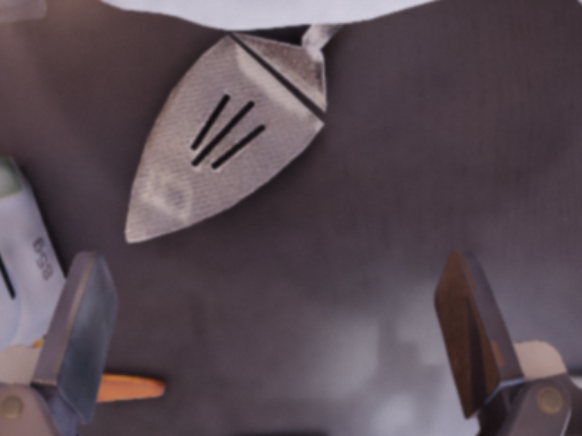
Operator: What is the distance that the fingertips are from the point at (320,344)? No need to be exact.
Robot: about 5 inches
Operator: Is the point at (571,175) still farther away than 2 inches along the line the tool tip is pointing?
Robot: yes
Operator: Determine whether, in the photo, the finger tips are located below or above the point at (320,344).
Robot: above
